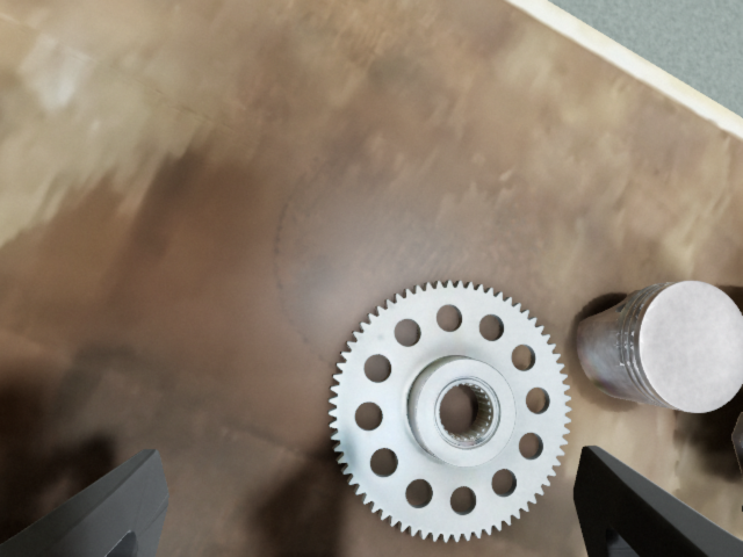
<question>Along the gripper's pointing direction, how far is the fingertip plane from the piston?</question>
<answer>Measured along the approach axis, the fingertips are short of the piston by 0.088 m.</answer>
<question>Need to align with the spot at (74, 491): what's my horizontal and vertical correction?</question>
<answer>Getting the TCP in line with the spot at (74, 491) takes 0.106 m left and 0.070 m down.</answer>
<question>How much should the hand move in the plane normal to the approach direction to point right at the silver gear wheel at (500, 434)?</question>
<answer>Aligning the claw with the silver gear wheel at (500, 434) in the end effector's frame takes 0.052 m right and 0.066 m down.</answer>
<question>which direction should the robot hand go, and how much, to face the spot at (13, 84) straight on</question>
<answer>Aligning the claw with the spot at (13, 84) in the gripper's frame takes 0.133 m left and 0.060 m up.</answer>
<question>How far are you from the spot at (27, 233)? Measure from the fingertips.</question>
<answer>The spot at (27, 233) sits 0.163 m from the gripper's fingertips.</answer>
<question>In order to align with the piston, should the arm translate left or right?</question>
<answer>From the hand's current position, the piston is to the right.</answer>
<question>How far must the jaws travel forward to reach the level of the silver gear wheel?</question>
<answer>Along the tool axis, the silver gear wheel sits beyond the tool tip by 0.084 m.</answer>
